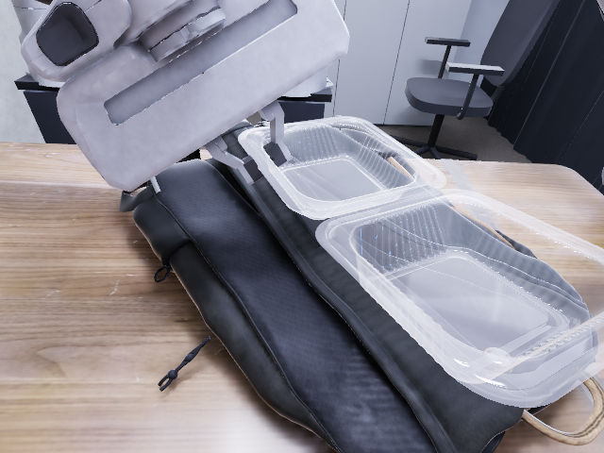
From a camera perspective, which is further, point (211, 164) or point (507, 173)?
point (507, 173)

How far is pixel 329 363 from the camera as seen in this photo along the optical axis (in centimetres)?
26.0

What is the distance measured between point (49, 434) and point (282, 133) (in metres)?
0.28

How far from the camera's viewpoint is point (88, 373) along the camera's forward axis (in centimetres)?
28.9

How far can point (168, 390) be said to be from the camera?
28.2 centimetres

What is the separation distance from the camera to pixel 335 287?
11.49 inches

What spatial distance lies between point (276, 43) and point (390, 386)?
24.6 cm

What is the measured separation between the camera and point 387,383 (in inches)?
9.59

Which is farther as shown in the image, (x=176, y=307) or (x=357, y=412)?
(x=176, y=307)

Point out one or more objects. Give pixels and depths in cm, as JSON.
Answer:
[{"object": "clear clamshell container", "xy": [478, 282], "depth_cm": 22.6}]

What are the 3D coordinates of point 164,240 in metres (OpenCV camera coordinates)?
(-0.136, 0.014, 0.352)

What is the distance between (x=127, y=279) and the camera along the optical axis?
0.37 m

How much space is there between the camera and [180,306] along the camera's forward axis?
345mm

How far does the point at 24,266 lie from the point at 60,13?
292mm

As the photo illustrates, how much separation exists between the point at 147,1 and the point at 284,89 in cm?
9.7

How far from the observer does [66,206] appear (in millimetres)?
455

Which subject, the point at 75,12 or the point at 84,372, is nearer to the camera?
the point at 75,12

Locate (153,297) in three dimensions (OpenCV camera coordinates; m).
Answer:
(-0.147, 0.071, 0.351)
